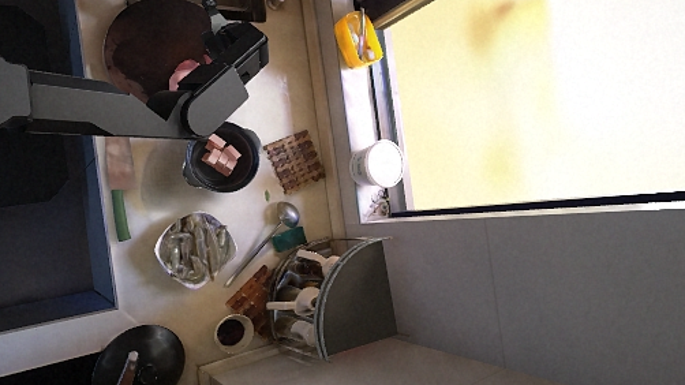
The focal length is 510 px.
Please compute the straight-line distance between the wooden trivet at (299, 164) and the corner rack at (360, 311).
A. 0.06 meters
B. 0.49 meters
C. 0.12 meters
D. 0.24 meters
Answer: B.
Give me the direct distance from the steel ladle at (287, 219) to the reddish-brown trivet at (254, 292).
A. 0.15 meters
B. 0.30 meters
C. 0.22 meters
D. 0.11 meters
Answer: C.
From this vantage point, how far off is the steel ladle at (287, 219)?
A. 1.46 meters
B. 2.46 meters
Answer: A.
Is the reddish-brown trivet at (254, 292) in excess of 0.8 meters from the lens?
A. No
B. Yes
Answer: B.
Tell me the distance from the camera to the corner rack at (360, 311).
A. 0.87 meters
B. 1.27 meters
Answer: B.
How do the spot at (340, 277) and the wooden trivet at (299, 164) compare, which is closer to the camera?
A. the spot at (340, 277)
B. the wooden trivet at (299, 164)
Answer: A.
